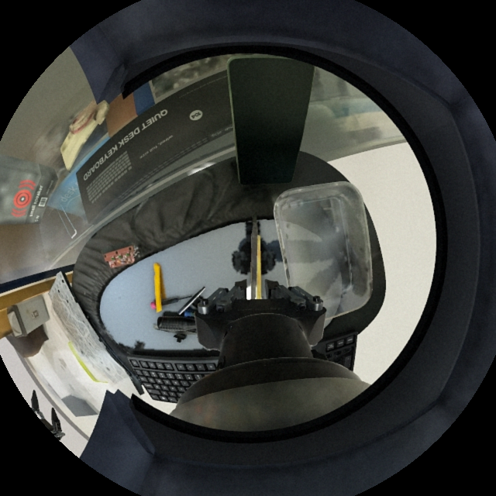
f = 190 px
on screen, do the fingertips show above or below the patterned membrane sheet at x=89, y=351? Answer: above
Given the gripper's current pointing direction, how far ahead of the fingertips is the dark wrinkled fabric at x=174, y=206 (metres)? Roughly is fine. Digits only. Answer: 0.02
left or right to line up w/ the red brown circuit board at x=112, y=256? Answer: left
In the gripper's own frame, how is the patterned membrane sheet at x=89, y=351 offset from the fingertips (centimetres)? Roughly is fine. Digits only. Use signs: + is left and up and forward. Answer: 37, -19, 1
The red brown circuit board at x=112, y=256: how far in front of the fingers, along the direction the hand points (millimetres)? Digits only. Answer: 14
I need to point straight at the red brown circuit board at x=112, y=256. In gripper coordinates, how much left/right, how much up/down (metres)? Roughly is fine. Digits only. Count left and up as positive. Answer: 0.23, 0.03
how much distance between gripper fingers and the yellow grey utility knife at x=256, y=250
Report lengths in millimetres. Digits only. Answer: 41
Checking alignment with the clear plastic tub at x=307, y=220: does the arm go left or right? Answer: right
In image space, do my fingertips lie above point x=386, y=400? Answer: yes
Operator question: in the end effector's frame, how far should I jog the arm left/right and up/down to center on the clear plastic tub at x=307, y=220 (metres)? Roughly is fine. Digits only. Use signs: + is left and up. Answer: -0.07, 0.08
